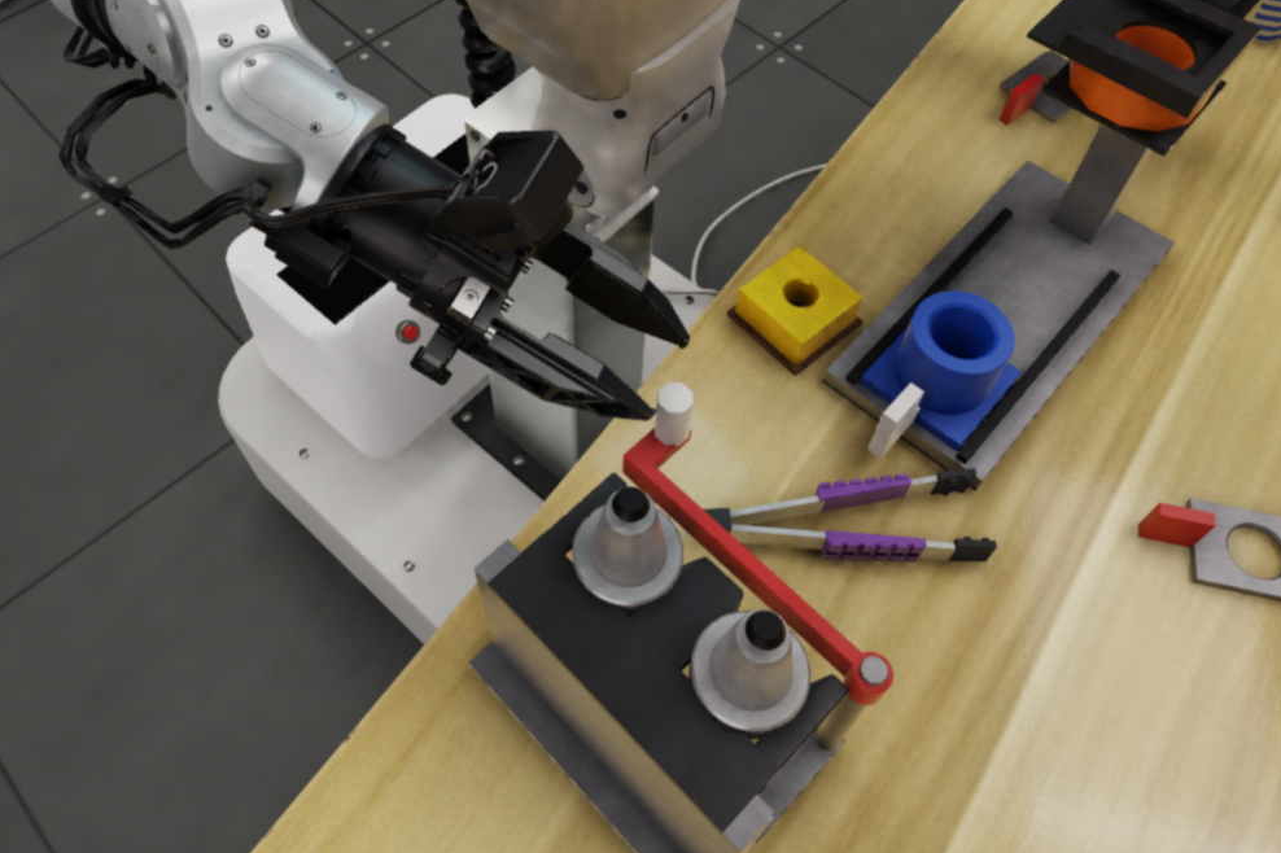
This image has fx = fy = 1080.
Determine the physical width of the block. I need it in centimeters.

roughly 6 centimeters

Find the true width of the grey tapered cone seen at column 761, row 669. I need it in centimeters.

roughly 4 centimeters

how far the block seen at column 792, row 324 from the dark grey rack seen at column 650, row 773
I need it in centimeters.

roughly 26 centimeters

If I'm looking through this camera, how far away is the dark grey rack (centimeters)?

roughly 40 centimeters

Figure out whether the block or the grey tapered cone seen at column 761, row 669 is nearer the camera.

the grey tapered cone

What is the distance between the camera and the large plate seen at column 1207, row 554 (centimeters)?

roughly 53 centimeters

